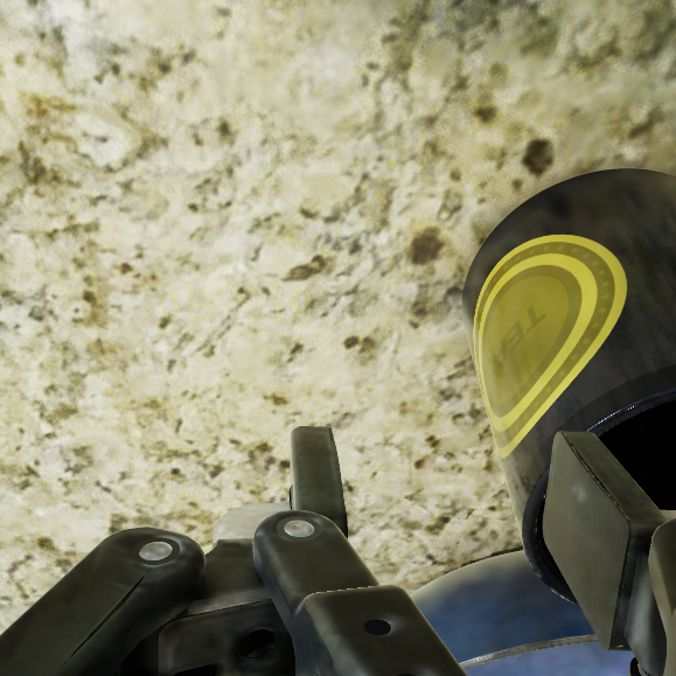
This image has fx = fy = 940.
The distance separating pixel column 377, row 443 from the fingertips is 6.7 inches.
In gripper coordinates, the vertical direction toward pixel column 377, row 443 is down.
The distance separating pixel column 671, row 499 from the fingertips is 5.3 inches.
